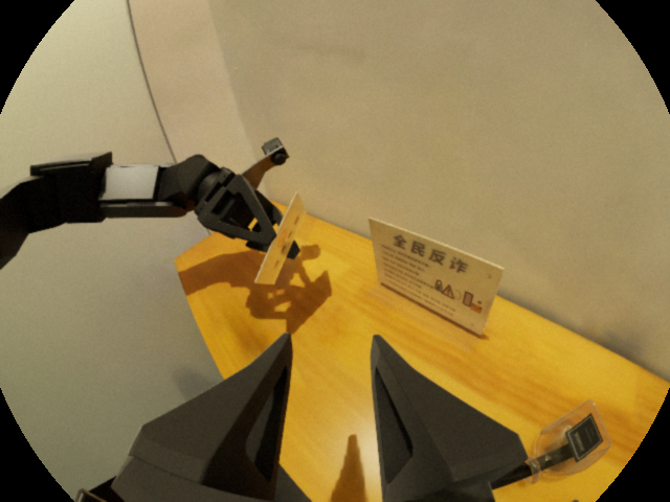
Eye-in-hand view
> Is the gripper more to the left than the acrylic sign seen at <421, 274> is? True or false?
true
> How much more forward travel do the fingers need to be level with the acrylic sign seen at <421, 274> (cm)?
14.2 cm
> So is pixel <432, 274> left of the fingers, or right of them?
right
